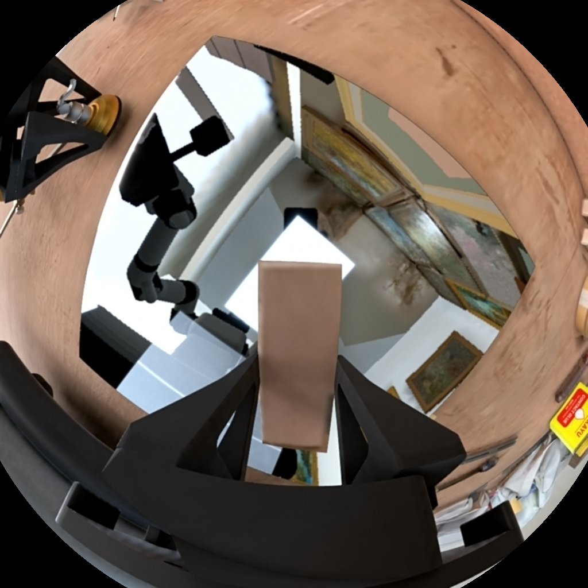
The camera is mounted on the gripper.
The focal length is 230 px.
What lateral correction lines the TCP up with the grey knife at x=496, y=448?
12.2 in to the right.
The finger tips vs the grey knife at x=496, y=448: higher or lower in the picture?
Higher.
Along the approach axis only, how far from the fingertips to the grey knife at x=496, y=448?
Approximately 0.3 in.
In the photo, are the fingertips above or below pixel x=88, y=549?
Above.
